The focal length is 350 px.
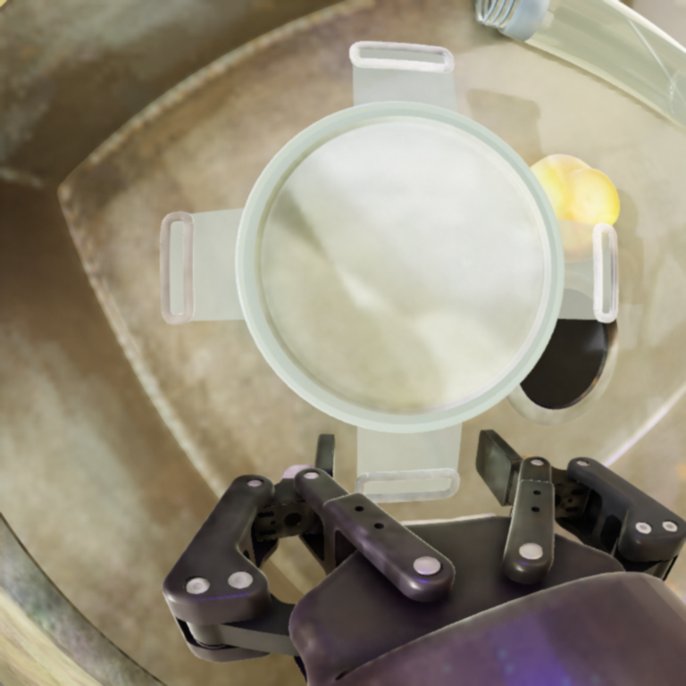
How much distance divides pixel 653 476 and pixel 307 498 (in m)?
0.24

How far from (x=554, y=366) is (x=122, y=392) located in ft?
0.93

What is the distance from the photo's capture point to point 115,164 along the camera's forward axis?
0.600ft

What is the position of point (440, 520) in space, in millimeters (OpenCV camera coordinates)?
(28, 51, 91)

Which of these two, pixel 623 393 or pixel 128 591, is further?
pixel 623 393

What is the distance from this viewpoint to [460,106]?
17.9cm

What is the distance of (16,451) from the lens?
9.0cm

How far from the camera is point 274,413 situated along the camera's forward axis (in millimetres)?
206

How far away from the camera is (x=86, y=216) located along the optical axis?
187 mm

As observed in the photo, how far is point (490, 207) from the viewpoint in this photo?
0.460 ft

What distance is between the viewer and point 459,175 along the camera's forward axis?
5.45 inches

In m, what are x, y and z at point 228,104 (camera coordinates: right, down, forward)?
(-0.072, -0.150, 0.179)

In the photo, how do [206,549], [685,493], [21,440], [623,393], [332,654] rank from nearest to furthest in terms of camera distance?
[332,654] → [206,549] → [21,440] → [685,493] → [623,393]

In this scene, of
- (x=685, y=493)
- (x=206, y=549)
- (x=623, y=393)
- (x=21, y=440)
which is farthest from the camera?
(x=623, y=393)

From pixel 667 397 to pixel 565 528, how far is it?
21.3 centimetres

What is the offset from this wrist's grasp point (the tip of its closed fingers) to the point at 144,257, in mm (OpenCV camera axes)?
(-155, -103, 26)

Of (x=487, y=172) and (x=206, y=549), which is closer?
(x=206, y=549)

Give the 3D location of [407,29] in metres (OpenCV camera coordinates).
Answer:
(0.044, -0.213, 0.170)

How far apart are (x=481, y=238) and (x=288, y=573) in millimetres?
249

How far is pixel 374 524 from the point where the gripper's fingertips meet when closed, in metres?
0.09

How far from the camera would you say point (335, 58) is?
0.17 meters

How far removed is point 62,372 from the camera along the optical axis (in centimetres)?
13.6

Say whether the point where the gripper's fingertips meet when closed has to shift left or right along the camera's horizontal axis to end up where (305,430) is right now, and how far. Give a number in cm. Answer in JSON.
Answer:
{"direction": "left", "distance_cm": 5.3}

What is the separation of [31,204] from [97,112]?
71mm

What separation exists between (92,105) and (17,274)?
10.8cm

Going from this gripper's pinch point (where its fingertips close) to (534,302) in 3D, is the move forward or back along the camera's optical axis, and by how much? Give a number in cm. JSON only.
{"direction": "back", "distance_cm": 2.0}

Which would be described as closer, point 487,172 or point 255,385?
point 487,172
